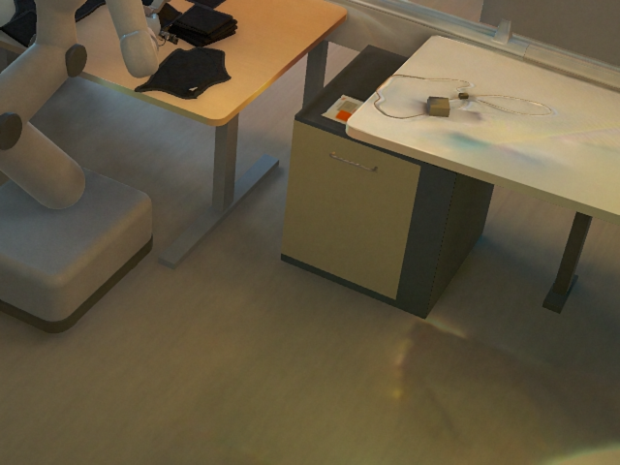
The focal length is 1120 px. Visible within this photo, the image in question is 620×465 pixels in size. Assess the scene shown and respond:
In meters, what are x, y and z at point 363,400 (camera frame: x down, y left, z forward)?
(0.536, -0.172, 3.560)

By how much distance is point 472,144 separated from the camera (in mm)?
3404

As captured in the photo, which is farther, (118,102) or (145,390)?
(118,102)

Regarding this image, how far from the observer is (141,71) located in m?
3.016

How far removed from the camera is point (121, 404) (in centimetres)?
345.4

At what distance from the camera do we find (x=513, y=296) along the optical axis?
402.0cm

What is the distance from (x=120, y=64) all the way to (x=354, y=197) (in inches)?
34.57

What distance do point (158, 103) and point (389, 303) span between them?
3.574 feet

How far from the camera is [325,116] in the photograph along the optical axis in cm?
365.0

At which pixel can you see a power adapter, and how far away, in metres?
(443, 106), 3.497 metres

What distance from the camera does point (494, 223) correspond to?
435.0cm

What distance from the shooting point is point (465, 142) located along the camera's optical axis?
3409mm

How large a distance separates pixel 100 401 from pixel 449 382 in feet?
3.690

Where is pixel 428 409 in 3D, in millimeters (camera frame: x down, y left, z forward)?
(564, -378, 3557)

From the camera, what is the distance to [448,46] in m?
3.872

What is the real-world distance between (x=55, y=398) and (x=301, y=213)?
41.16 inches

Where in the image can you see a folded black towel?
(201,15)

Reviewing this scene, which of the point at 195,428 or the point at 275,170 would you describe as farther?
the point at 275,170

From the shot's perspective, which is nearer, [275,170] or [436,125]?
[436,125]
